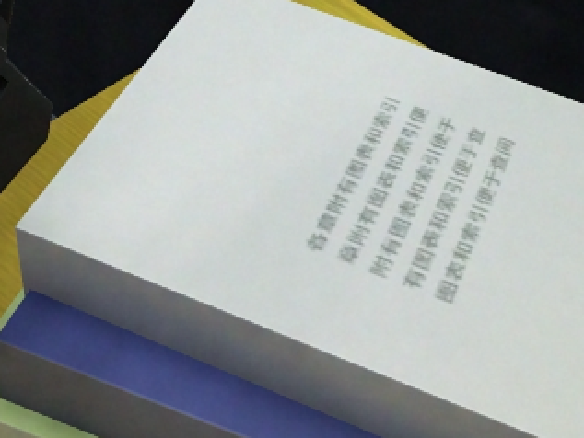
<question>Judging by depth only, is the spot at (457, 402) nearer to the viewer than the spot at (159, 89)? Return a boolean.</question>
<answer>True</answer>
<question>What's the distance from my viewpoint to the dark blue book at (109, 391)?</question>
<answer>0.336m</answer>
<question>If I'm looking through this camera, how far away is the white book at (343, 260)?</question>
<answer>0.335m</answer>
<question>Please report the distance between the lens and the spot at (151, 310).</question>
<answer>0.334m</answer>
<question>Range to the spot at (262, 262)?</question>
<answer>0.332m</answer>
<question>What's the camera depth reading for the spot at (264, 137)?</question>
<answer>0.367m</answer>
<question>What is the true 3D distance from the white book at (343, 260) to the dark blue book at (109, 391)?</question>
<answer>0.083m</answer>
